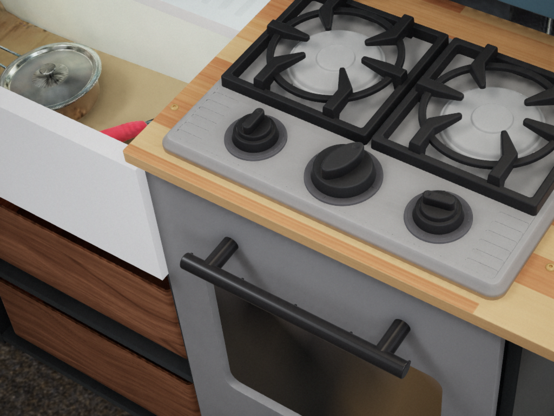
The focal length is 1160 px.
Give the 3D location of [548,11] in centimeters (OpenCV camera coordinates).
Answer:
(20.9, -15.1, 88.9)

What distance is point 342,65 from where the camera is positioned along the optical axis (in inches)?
36.10

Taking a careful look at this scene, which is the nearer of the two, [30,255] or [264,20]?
[264,20]

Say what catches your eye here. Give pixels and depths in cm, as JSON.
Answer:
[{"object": "knob", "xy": [350, 168], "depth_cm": 83.4}]

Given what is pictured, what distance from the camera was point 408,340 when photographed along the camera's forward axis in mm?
858

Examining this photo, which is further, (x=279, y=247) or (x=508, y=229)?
(x=279, y=247)

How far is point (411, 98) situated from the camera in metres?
0.884

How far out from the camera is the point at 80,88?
41.39 inches

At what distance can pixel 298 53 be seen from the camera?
914mm

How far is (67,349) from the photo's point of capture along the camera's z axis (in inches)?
53.01

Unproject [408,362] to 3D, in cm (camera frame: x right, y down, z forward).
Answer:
(9.3, 11.0, 82.1)

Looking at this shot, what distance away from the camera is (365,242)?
82.0 cm

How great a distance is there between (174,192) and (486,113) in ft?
0.815

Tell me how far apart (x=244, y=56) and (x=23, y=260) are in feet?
1.445

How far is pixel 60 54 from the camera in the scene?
1090 mm

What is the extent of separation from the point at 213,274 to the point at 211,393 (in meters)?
0.288

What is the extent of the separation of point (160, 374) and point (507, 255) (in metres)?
0.542

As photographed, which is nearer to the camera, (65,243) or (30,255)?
(65,243)
